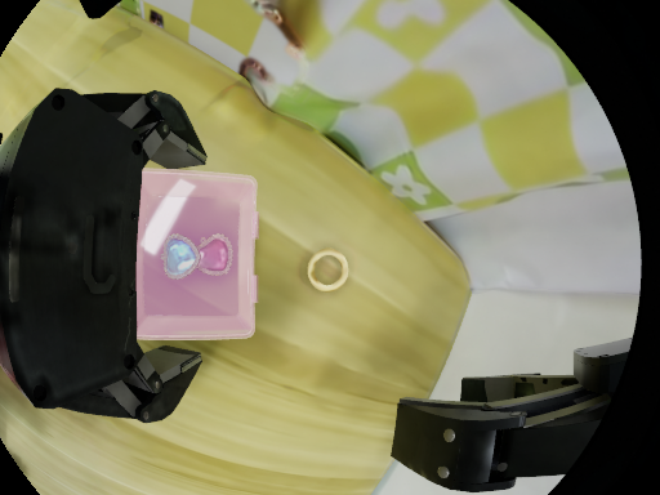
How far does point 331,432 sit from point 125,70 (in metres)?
0.414

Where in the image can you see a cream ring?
(340, 281)

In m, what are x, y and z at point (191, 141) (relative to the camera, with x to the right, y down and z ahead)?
(-0.072, -0.055, 0.116)

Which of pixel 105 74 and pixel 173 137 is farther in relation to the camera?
pixel 105 74

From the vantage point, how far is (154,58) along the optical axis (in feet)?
0.534

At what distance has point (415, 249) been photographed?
28.9 centimetres

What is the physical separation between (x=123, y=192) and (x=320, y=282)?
7.08 inches

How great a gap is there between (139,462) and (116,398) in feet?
0.601

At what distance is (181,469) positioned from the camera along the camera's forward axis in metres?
0.155

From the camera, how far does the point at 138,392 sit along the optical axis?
0.282 feet

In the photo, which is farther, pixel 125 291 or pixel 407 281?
pixel 407 281

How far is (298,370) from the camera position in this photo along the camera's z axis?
21.8 centimetres

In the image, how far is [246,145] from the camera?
207mm

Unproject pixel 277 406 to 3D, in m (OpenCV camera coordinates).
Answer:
(-0.048, 0.145, 0.206)

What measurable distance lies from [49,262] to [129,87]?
219 millimetres

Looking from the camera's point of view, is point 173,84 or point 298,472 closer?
point 173,84

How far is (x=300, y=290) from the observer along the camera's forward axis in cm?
22.4

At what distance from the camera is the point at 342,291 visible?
9.54 inches
